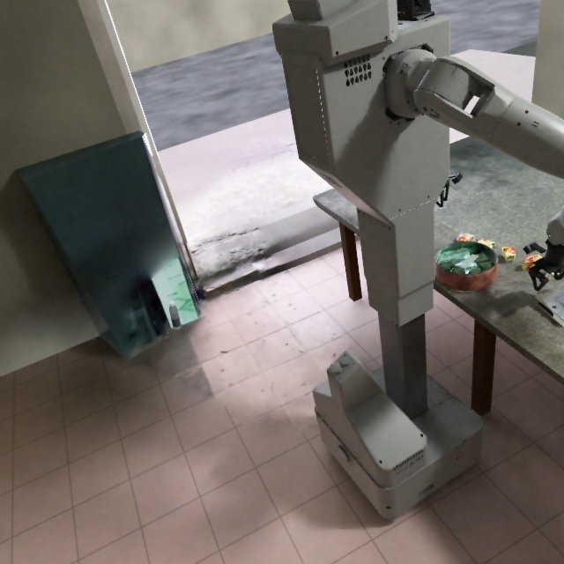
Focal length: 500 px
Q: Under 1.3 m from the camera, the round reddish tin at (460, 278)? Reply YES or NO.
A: NO.
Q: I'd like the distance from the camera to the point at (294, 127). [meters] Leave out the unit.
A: 1.33
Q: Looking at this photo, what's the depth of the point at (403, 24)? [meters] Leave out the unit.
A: 1.22
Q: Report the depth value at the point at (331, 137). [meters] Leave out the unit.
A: 1.20
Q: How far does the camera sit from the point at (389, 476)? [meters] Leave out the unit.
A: 1.72
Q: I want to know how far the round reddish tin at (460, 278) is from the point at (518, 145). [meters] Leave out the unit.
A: 0.81
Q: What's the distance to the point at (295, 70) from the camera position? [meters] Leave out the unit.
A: 1.21
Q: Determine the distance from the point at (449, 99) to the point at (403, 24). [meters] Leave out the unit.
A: 0.28
